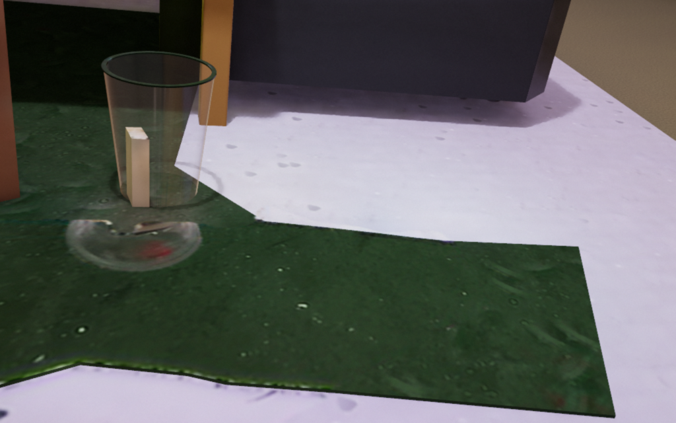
Depth ordering question: the surface at (367, 76) in front of the clear cup at (156, 106) relative to the camera? True or false? false
distance the surface at (416, 20) and the clear cup at (156, 106) 44.8 cm
From where this photo was taken, how far away is the surface at (345, 25)? 90.1 cm
